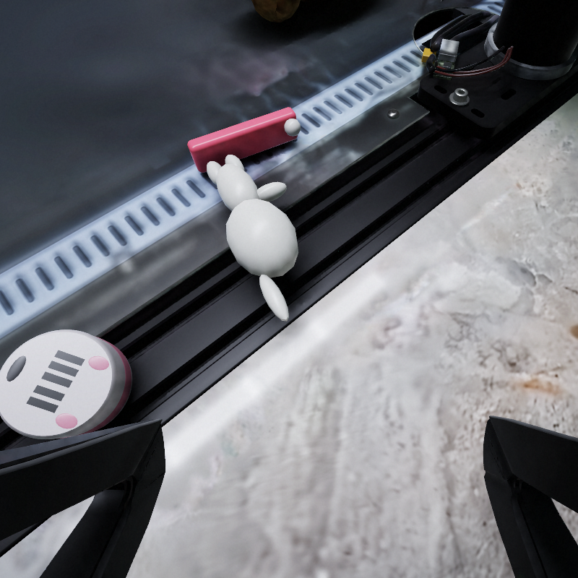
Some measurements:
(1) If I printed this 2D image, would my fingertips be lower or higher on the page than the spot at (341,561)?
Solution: higher
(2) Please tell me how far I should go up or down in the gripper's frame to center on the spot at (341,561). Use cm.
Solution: down by 9.0 cm
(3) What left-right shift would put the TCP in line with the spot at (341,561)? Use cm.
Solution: right by 0.3 cm
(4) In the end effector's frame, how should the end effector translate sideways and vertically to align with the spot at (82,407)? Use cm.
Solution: left by 10.9 cm, down by 2.9 cm
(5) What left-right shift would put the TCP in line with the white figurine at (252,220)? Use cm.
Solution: left by 4.3 cm
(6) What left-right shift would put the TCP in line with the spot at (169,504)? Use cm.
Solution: left by 7.3 cm
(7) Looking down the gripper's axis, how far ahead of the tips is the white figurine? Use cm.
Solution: 12.2 cm
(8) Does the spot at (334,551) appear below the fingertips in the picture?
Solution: yes
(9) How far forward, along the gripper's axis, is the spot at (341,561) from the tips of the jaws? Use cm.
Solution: 6.0 cm
